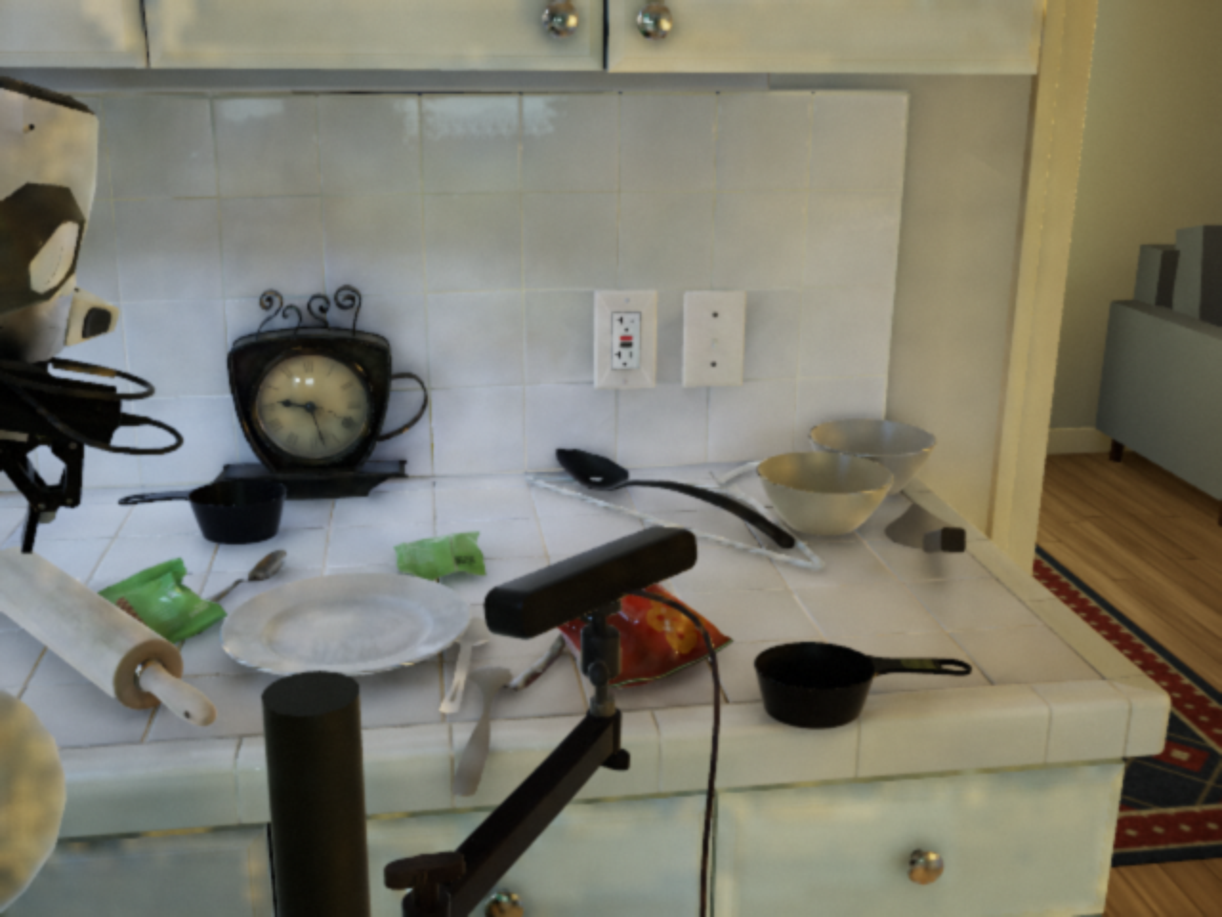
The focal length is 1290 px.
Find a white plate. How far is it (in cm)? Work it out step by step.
Pixel: (373, 616)
Endpoints: (223, 624), (469, 624)
Size in the image = 469 - 223 = 246 px
Real size: about 21.1 cm
Distance = focal length * real size / size in the image = 1290 * 21.1 / 246 = 110.6 cm
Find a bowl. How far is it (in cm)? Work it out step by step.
Pixel: (816, 503)
Endpoints: (766, 492), (885, 492)
Size in the image = 885 - 766 = 119 px
Real size: about 12.4 cm
Distance = focal length * real size / size in the image = 1290 * 12.4 / 119 = 134.4 cm
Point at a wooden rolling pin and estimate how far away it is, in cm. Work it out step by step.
Pixel: (132, 660)
Endpoints: (82, 673), (123, 611)
Size in the image = sqrt((123 - 82)^2 + (673 - 611)^2) = 74 px
Real size: about 5.7 cm
Distance = focal length * real size / size in the image = 1290 * 5.7 / 74 = 99.4 cm
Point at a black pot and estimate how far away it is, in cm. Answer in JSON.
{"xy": [820, 679], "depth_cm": 104.1}
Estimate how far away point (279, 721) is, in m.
0.370
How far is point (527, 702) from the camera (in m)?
1.024
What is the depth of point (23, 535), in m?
0.970
